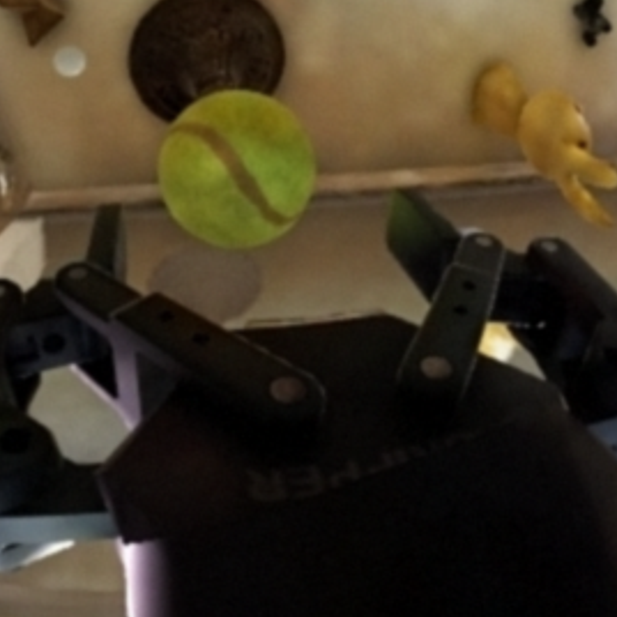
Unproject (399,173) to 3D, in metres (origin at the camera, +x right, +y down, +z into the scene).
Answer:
(0.070, -0.096, 0.380)

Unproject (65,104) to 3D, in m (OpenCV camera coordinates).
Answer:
(-0.145, -0.120, 0.273)

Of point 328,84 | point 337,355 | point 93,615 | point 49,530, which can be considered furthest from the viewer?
point 328,84

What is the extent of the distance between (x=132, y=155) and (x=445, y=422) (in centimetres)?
29.0

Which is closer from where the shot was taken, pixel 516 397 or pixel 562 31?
pixel 516 397

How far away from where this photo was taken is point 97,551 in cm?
19.1

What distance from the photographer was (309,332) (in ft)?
0.34

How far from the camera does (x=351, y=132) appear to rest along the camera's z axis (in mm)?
344

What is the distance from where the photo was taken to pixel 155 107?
286 millimetres

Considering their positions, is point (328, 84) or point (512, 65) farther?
point (512, 65)

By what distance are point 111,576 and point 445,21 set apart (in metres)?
0.35

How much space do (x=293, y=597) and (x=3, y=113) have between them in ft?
1.05

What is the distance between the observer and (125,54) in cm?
25.9

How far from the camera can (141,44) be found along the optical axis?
253 mm

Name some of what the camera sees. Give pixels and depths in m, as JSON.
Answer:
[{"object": "tennis ball", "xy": [210, 178], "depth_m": 0.177}]

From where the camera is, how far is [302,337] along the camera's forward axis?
10.3 centimetres

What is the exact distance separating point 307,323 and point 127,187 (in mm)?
266

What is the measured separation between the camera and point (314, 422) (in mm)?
79
